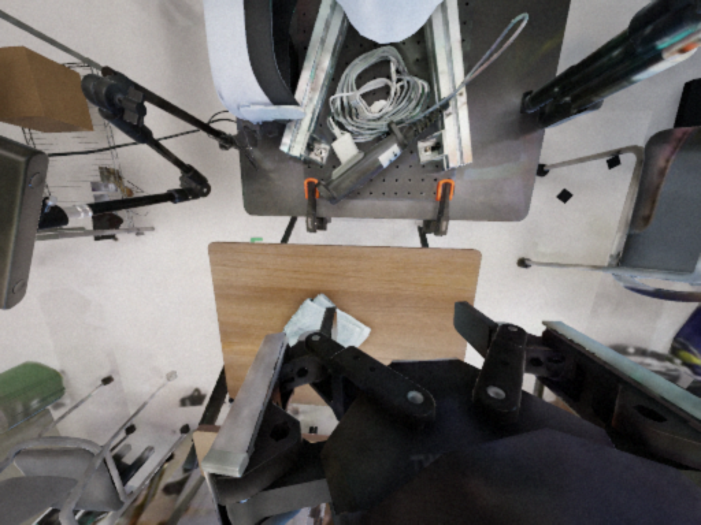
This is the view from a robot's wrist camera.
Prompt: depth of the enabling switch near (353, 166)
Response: ~15.0 inches

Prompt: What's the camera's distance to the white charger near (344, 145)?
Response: ~15.3 inches

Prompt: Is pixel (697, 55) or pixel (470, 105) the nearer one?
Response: Pixel (470, 105)

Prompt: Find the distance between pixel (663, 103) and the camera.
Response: ~37.2 inches

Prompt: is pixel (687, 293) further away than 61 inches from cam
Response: Nope

